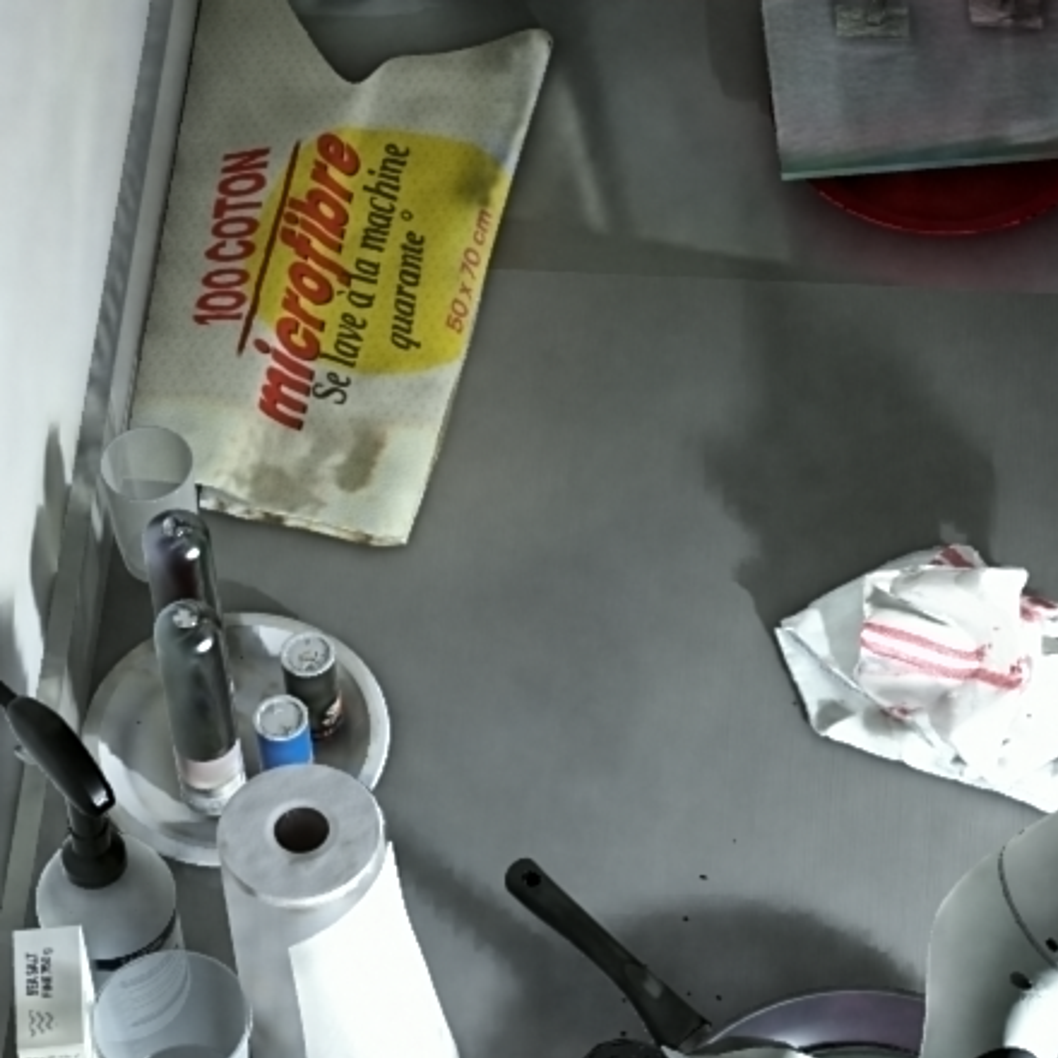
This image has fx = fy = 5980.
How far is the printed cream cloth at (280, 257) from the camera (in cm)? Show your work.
Physical size ≈ 26.0 cm
Endpoints: (161, 237), (480, 291)
Size in pixels = sqrt((480 - 161)^2 + (291 - 237)^2) = 324 px
Depth = focal length * physical size / size in pixels = 5980 * 26.0 / 324 = 479.9 cm
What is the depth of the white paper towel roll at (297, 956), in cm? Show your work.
Physical size ≈ 13.0 cm
Endpoints: (238, 975), (408, 923)
Size in pixels = sqrt((408 - 238)^2 + (975 - 923)^2) = 178 px
Depth = focal length * physical size / size in pixels = 5980 * 13.0 / 178 = 436.7 cm
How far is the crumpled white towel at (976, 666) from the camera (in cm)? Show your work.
Physical size ≈ 12.1 cm
Endpoints: (933, 729), (1026, 596)
Size in pixels = sqrt((1026 - 933)^2 + (729 - 596)^2) = 162 px
Depth = focal length * physical size / size in pixels = 5980 * 12.1 / 162 = 446.7 cm
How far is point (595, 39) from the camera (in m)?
4.89
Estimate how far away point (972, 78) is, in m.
4.82
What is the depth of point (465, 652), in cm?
454.6
